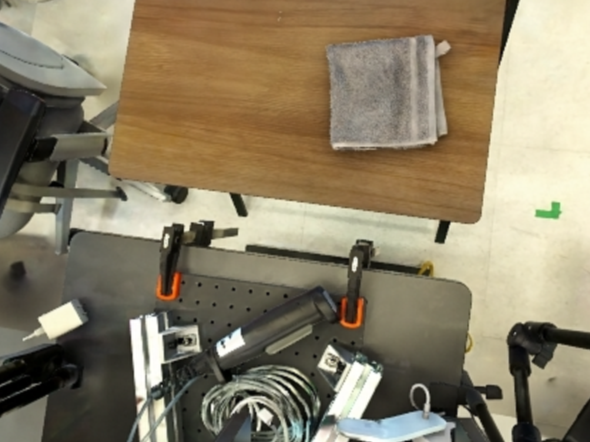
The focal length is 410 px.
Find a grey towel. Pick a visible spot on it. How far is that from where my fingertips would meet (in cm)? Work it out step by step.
Where the fingertips would meet: pixel (353, 423), depth ~ 18.6 cm
Grey towel: pixel (366, 113), depth ~ 64.2 cm
Ahead = object depth - fingertip depth = 64.2 - 18.6 = 45.6 cm
Right of the fingertips ~ 1.9 cm
Down from the fingertips ~ -23.1 cm
Distance = sqrt(ahead**2 + right**2 + down**2) = sqrt(45.6**2 + 1.9**2 + (-23.1)**2) = 51.2 cm
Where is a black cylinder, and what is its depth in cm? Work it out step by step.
Location: (248, 345)
Edge pixels: (153, 398), (331, 300)
Apparent span = sqrt((331 - 153)**2 + (398 - 300)**2) = 203 px
Physical span ~ 25.9 cm
Depth = focal length * physical span / apparent span = 410 * 25.9 / 203 = 52.3 cm
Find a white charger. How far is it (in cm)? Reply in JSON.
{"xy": [73, 310], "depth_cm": 59.5}
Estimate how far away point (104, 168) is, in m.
1.301
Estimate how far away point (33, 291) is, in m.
1.475
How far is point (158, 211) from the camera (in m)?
1.443
